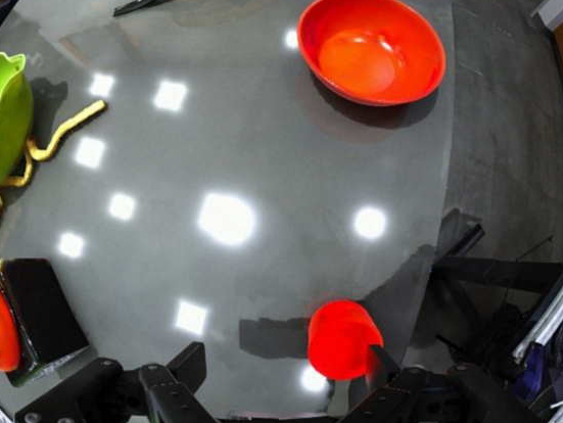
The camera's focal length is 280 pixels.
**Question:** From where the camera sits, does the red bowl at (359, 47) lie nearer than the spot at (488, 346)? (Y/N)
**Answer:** Y

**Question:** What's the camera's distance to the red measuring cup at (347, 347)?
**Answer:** around 215 mm

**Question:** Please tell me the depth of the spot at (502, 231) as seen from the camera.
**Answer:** around 1099 mm

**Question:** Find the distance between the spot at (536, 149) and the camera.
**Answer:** around 1134 mm

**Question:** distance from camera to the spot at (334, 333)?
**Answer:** around 215 mm

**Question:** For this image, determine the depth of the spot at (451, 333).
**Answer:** around 1060 mm

